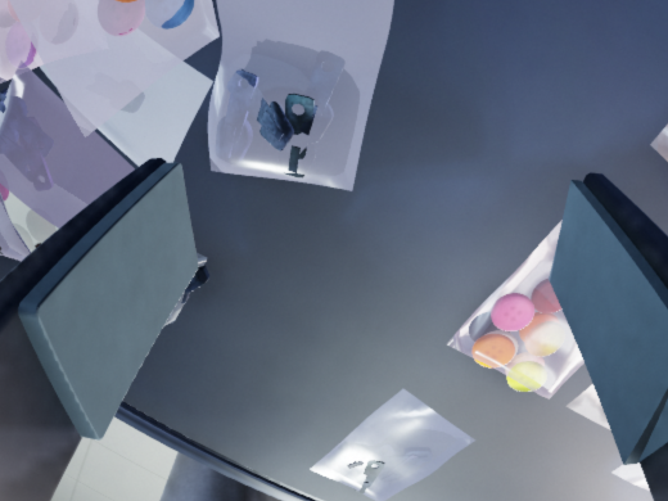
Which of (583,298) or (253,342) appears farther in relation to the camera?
(253,342)

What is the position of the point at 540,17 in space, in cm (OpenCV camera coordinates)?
(5.4, -6.4, 11.3)

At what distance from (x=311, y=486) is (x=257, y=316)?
0.356 ft

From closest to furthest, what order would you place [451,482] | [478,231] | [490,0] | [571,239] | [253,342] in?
[571,239] < [490,0] < [478,231] < [253,342] < [451,482]

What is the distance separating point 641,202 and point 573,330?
0.093 meters

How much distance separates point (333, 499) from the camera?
22.9 centimetres

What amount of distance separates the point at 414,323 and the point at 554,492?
140 millimetres

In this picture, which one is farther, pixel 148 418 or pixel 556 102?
pixel 148 418

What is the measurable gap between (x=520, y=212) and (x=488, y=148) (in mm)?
24

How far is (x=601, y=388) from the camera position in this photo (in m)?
0.057

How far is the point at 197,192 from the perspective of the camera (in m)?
0.151

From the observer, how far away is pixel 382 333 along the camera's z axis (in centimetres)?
17.0

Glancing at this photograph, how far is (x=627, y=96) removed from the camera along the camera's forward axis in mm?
119

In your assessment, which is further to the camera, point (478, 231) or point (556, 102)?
point (478, 231)

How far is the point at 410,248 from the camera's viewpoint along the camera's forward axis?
15.2 cm

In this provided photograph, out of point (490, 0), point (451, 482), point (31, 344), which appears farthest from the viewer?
point (451, 482)

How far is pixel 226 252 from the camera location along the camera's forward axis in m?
0.161

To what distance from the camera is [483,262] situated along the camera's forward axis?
0.498 ft

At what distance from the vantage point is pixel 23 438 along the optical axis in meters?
0.044

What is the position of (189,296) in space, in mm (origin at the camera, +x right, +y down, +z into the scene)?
(-53, 16, 172)

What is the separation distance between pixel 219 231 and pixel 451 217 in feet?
0.246

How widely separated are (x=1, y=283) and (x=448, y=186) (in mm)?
120

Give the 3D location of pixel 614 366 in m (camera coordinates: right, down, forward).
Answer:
(0.036, 0.015, 0.054)
